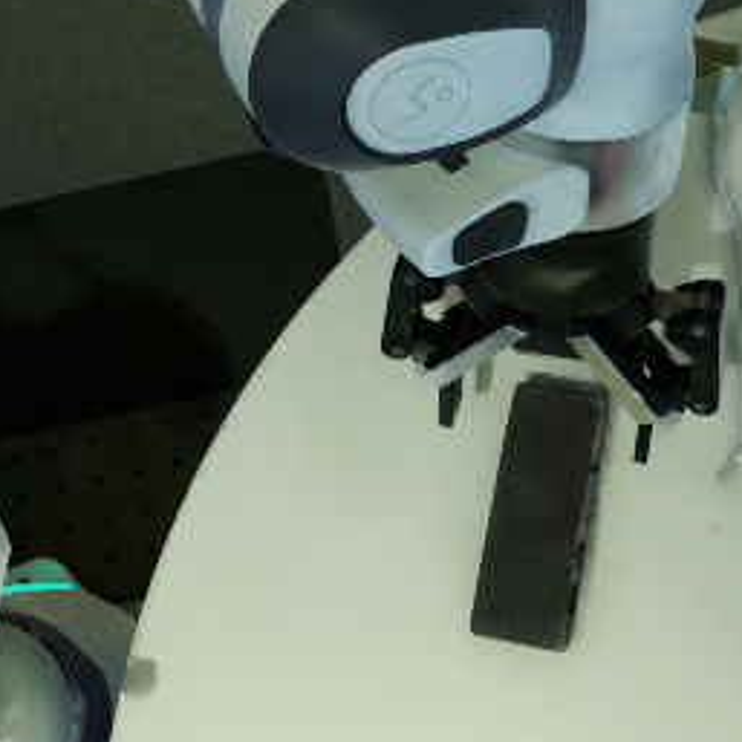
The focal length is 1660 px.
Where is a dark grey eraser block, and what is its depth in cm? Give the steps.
Position in the image: (521, 555)
Edges: (518, 643), (562, 387)
Size in the image = sqrt((562 - 518)**2 + (643 - 387)**2) = 260 px
True size ~ 12.6 cm
Depth = focal length * true size / size in the image = 1660 * 12.6 / 260 = 80.4 cm
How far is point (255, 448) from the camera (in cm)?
85.1
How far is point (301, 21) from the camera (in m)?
0.50
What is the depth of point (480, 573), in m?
0.80
